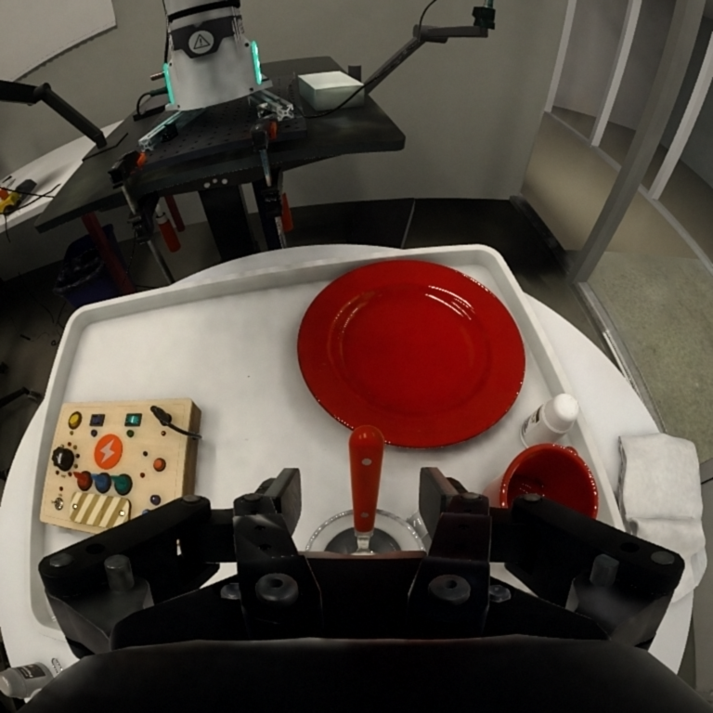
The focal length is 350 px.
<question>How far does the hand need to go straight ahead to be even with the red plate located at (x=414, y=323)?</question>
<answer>About 26.9cm.</answer>
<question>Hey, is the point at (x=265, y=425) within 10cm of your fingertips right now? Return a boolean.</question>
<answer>False</answer>
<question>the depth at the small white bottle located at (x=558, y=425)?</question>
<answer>About 28.0cm.</answer>
